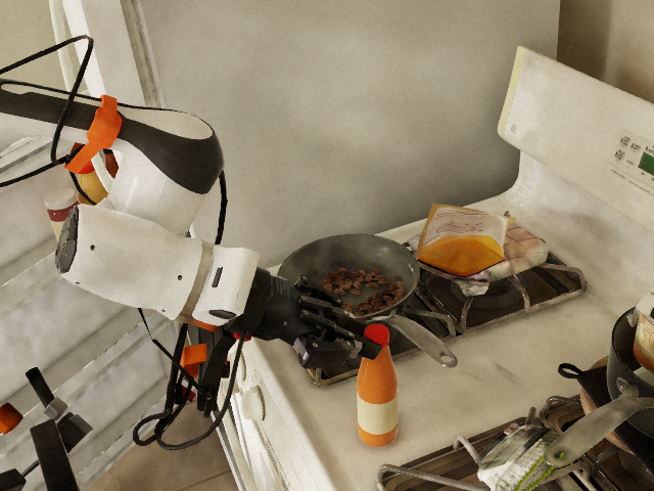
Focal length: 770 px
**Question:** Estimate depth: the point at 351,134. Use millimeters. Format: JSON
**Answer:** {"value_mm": 1238}

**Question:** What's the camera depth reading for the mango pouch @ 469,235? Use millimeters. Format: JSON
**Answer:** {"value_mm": 1111}

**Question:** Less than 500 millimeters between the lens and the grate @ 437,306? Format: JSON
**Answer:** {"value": false}

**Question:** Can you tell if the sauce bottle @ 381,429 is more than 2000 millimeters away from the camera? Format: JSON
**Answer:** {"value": false}

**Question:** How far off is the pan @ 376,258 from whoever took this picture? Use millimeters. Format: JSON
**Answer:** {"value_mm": 1183}

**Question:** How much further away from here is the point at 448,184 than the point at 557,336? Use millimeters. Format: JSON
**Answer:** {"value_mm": 287}

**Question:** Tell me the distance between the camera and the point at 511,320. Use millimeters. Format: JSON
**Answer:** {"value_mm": 1112}

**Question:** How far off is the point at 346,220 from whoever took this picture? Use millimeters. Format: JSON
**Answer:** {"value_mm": 1318}

